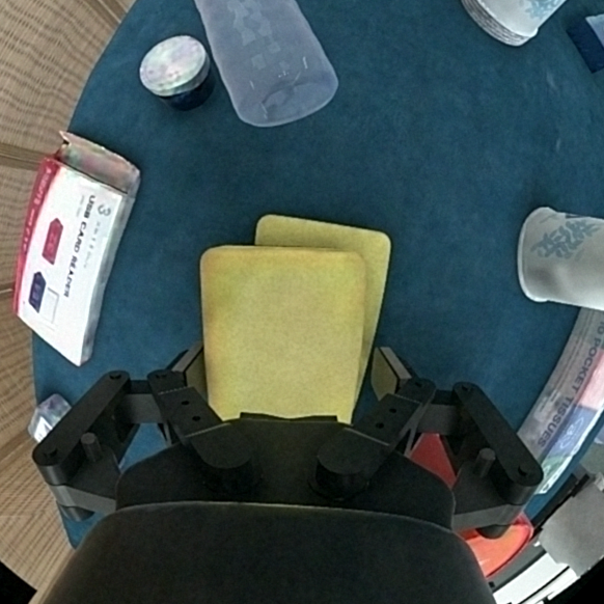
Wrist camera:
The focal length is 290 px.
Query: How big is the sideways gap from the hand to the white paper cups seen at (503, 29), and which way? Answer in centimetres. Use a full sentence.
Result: The left/right gap between the gripper fingers and the white paper cups seen at (503, 29) measures 16.9 cm right.
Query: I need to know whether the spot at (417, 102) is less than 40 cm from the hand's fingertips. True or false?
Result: true
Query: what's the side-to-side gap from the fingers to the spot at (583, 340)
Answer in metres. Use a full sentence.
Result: The off-center distance of the spot at (583, 340) from the gripper centerline is 0.265 m right.
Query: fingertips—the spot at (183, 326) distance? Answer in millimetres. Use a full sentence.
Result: The distance separating the spot at (183, 326) from the fingertips is 80 mm.
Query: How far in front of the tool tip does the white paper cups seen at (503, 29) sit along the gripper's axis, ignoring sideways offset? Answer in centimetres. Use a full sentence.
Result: The axial distance from the jaws to the white paper cups seen at (503, 29) is 2.0 cm.
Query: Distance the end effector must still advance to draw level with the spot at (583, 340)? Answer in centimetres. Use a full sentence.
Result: In the pointing direction, the distance still to close between the jaws and the spot at (583, 340) is 2.0 cm.
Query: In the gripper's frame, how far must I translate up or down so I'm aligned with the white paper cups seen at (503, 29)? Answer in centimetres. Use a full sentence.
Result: In the gripper's frame, the vertical correction needed to align with the white paper cups seen at (503, 29) is 24.3 cm up.
